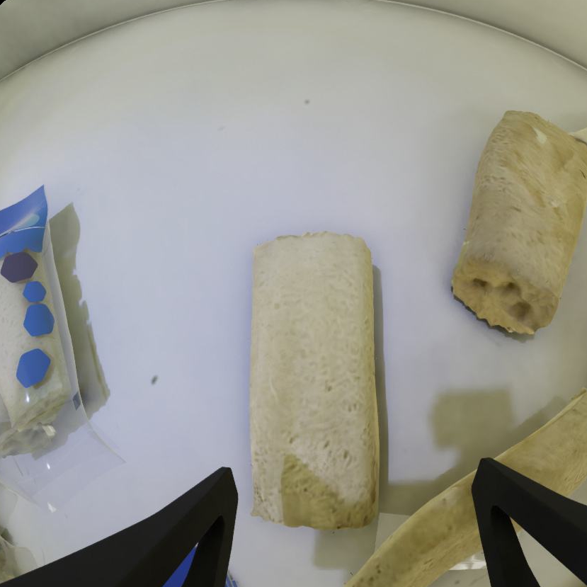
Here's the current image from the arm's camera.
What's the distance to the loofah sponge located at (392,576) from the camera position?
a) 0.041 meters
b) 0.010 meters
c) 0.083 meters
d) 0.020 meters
c
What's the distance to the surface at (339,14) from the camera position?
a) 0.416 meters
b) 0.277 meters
b
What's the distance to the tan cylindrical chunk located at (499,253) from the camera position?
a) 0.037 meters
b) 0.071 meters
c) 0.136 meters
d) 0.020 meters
c
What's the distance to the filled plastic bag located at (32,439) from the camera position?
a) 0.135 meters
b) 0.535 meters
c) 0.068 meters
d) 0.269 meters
a
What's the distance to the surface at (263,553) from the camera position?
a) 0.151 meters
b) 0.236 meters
a
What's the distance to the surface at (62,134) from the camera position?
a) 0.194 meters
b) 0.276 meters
b
